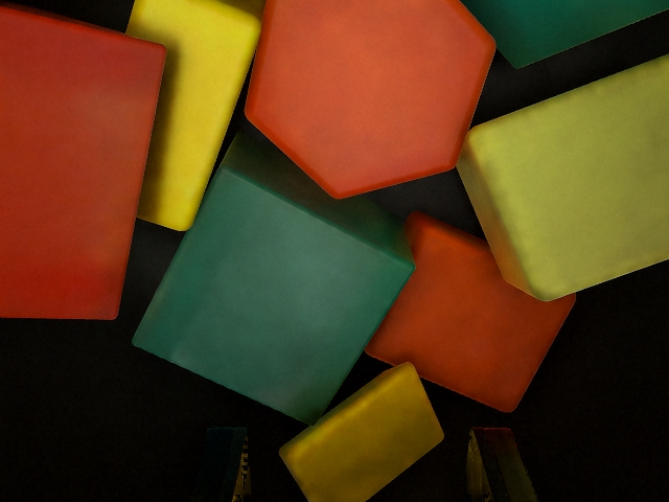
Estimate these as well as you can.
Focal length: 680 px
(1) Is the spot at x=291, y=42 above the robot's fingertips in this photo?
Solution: yes
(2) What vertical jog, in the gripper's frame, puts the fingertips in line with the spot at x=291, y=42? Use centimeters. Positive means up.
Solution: 7.3
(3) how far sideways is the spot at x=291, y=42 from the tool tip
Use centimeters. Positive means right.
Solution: -1.0
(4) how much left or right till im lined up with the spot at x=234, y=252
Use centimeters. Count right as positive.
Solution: -2.1
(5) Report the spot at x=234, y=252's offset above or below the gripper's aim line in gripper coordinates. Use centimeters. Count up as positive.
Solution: 3.8
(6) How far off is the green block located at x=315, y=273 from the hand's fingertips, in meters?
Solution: 0.036
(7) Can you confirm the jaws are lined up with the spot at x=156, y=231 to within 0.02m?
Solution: no
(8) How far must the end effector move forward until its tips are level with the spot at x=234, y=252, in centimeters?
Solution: 1.0
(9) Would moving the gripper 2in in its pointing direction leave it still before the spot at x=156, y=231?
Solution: no
